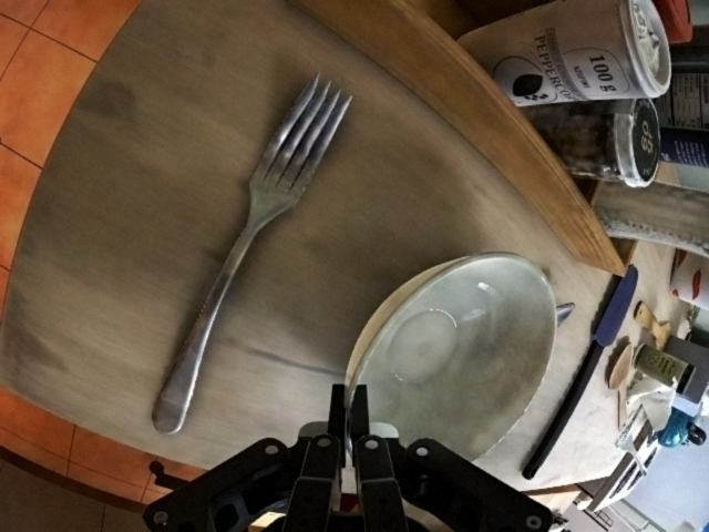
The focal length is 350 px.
**Question:** What's nearer the camera in this picture, the wooden spoon at (615,371) or the spatula at (608,333)?
**Answer:** the spatula

**Question:** I'm trying to figure out how much farther back the small spice jar at (646,359) is than the metal utensil at (265,201). Any idea?
**Answer:** about 24.6 cm

**Question:** Compare the surface at (463,448) with the surface at (317,58): which one is closer to the camera?
**Answer:** the surface at (317,58)

**Question:** If you measured straight from the small spice jar at (646,359) to the metal utensil at (265,201) with a ruler, what would you get?
**Answer:** about 59.0 cm

**Question:** Where along the depth axis is the surface at (28,420), counting from the camera?
**Answer:** about 85.5 cm

